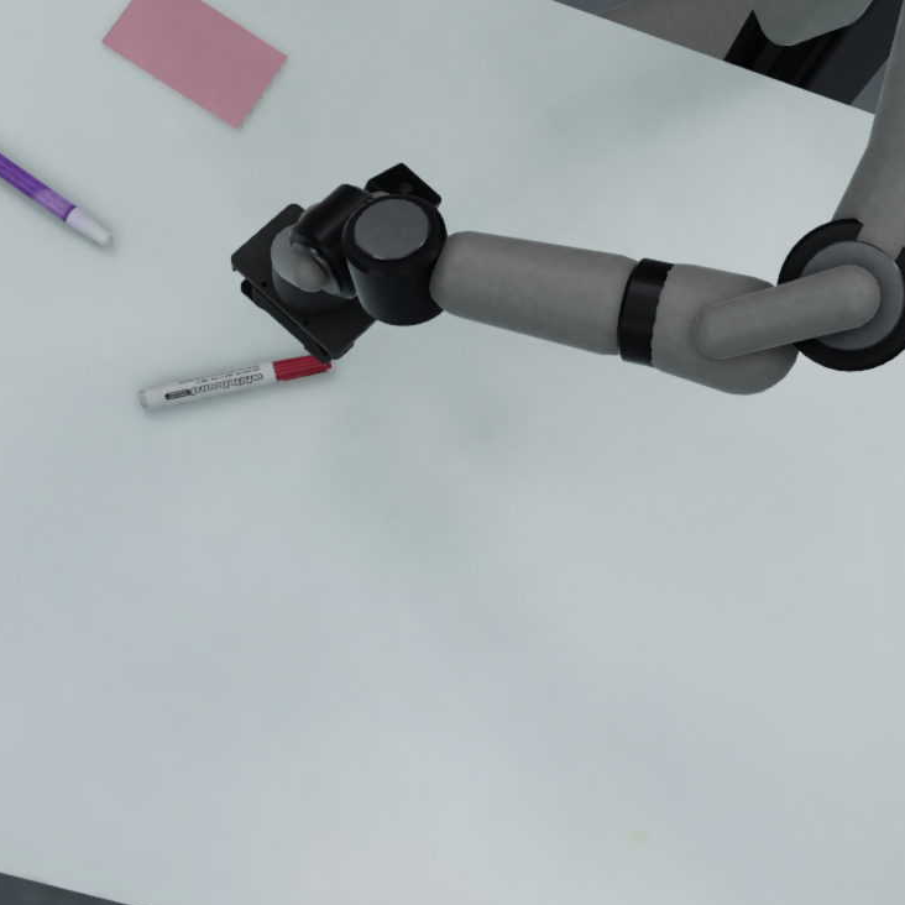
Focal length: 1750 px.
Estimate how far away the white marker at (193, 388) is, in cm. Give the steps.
Real size ≈ 10.4 cm
Endpoints: (139, 400), (274, 371)
Apparent size = sqrt((274 - 139)^2 + (400 - 371)^2) = 138 px
Distance from the camera = focal length * real size / apparent size = 1750 * 10.4 / 138 = 131.9 cm
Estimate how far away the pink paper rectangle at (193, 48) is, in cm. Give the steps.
Real size ≈ 12.4 cm
Endpoints: (127, 5), (262, 93)
Apparent size = sqrt((262 - 127)^2 + (93 - 5)^2) = 161 px
Distance from the camera = focal length * real size / apparent size = 1750 * 12.4 / 161 = 134.8 cm
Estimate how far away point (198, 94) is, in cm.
139.5
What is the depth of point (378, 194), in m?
1.131
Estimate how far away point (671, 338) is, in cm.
103.3
